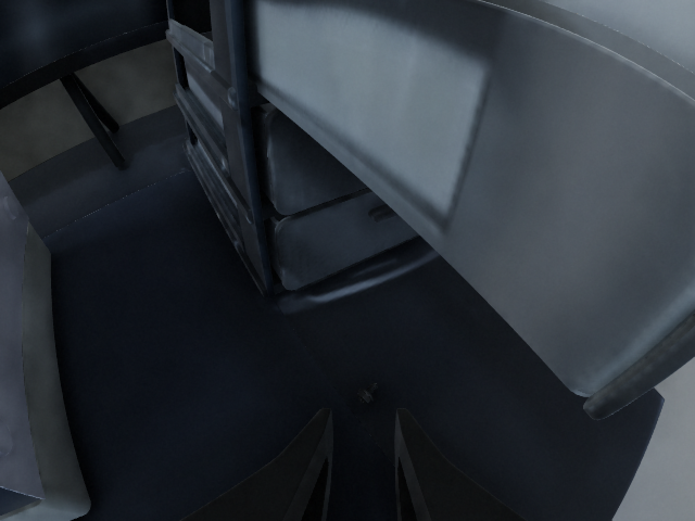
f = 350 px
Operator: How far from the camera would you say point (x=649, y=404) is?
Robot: Approximately 12.9 cm
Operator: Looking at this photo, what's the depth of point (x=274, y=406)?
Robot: Approximately 13.3 cm
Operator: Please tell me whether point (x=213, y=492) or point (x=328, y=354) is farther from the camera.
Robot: Point (x=328, y=354)
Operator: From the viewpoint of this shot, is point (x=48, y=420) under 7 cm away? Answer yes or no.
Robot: No
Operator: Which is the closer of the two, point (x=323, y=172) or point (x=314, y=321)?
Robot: Point (x=323, y=172)
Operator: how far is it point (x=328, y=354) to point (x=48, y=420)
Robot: Approximately 12.8 cm
